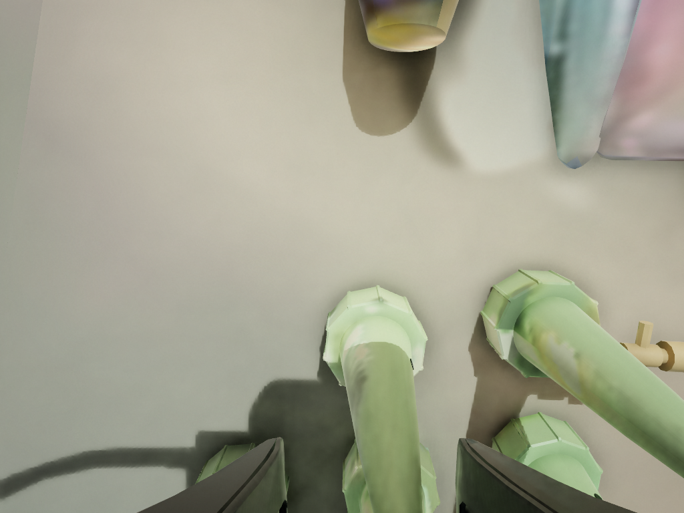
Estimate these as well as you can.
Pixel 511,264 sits 14.3 cm from the camera.
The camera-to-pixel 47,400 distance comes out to 15.6 cm.
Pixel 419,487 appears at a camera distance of 7.3 cm.
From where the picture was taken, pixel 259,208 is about 14.1 cm away.
